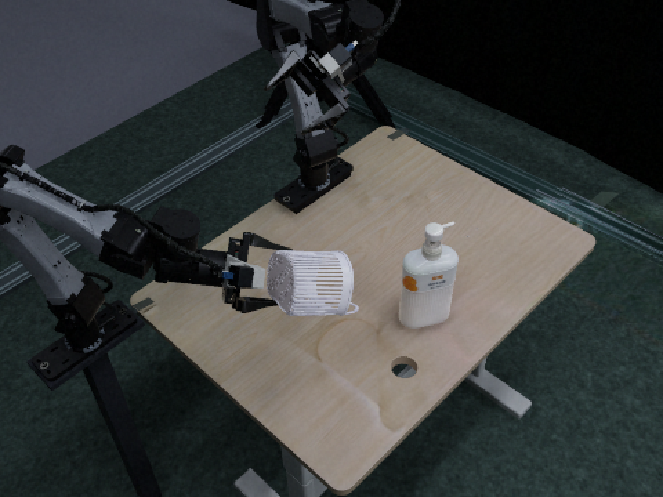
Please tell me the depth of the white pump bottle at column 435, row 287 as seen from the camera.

1.36 m.

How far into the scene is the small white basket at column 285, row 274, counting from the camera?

1.14 m.

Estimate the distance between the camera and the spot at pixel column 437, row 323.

1.45 m.

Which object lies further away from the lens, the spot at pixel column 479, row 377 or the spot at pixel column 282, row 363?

The spot at pixel column 479, row 377.

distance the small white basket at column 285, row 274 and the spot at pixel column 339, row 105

0.30 m.

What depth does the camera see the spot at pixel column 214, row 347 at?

1.42 m.

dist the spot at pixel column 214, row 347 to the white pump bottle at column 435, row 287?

0.43 m.

